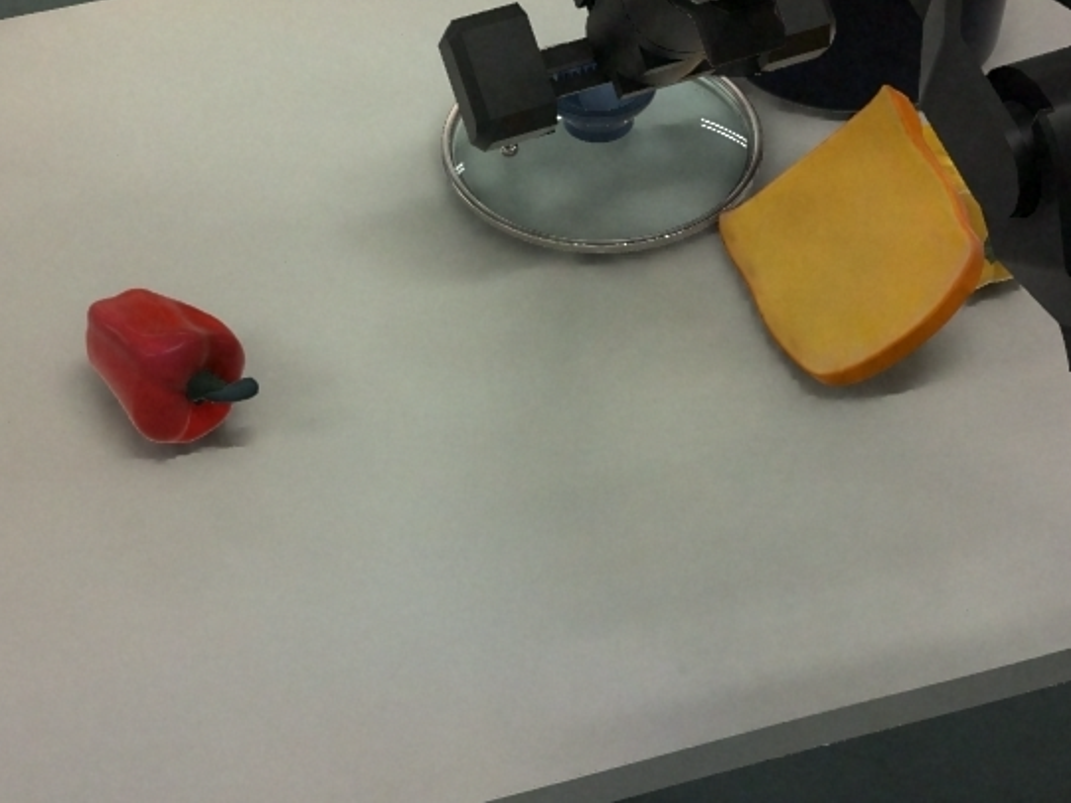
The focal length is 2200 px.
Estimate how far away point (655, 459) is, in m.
1.02
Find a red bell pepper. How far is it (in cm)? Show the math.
Location: (170, 394)
Edge pixels: (122, 292), (217, 426)
Apparent size = √((217 - 122)² + (426 - 292)²) = 164 px
Physical size ≈ 7.8 cm
Distance from the camera = focal length × physical size / apparent size = 2200 × 7.8 / 164 = 104.6 cm
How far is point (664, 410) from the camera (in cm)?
104.5
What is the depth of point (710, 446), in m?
1.03
